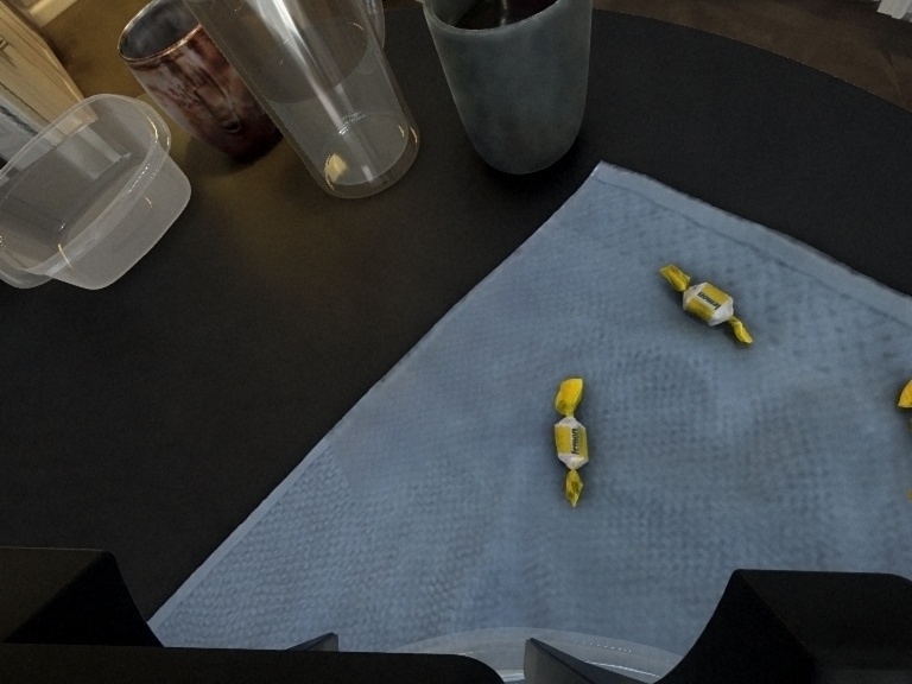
The side of the gripper that the sweet seen at (x=571, y=441) is on is the right.
The gap between the jaw tips and the spot at pixel (x=424, y=249) is about 23.6 cm.
Distance from the fingertips to the spot at pixel (x=570, y=244): 22.1 cm.
In gripper coordinates, the offset from the fingertips to the spot at pixel (x=49, y=368) is 32.0 cm left, 0.3 cm up and 24.5 cm forward.
